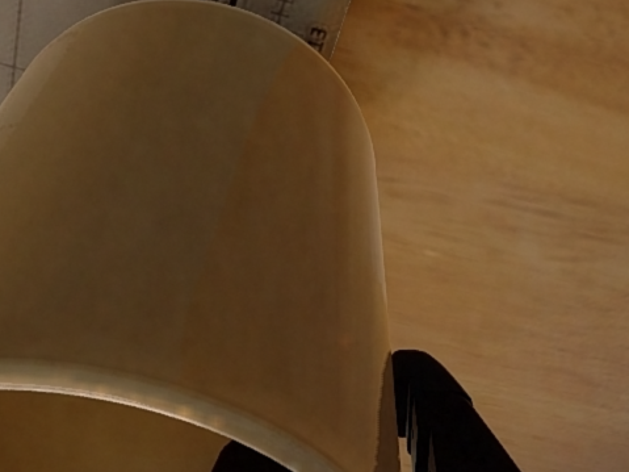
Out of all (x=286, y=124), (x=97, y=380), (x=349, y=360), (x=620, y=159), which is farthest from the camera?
(x=620, y=159)

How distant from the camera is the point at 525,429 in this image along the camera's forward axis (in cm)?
28.0

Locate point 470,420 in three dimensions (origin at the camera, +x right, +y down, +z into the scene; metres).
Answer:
(0.021, 0.024, 0.132)

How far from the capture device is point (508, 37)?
205 mm

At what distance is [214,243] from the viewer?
0.115 m

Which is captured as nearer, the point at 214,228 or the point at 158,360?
the point at 158,360

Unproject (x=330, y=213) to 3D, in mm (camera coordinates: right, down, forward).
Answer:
(2, -3, 137)

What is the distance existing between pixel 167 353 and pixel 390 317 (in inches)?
6.39

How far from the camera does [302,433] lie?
0.098m

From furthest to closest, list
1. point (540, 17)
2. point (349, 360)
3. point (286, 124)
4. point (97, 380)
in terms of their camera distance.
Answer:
1. point (540, 17)
2. point (286, 124)
3. point (349, 360)
4. point (97, 380)

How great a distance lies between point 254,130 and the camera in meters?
0.139

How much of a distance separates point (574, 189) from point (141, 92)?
0.401ft

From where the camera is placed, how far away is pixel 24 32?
0.207m

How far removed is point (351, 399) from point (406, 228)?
12.8 centimetres

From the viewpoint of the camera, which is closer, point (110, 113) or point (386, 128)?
point (110, 113)

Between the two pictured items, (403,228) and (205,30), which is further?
(403,228)

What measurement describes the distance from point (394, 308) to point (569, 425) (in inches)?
2.61

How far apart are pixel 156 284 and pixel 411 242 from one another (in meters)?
0.140

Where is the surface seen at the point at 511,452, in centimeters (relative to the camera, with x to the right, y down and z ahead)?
(5.7, 6.3, 28.7)

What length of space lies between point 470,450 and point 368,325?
0.068ft

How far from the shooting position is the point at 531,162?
224mm

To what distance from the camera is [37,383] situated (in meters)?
0.091

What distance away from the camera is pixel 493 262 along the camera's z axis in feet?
0.796
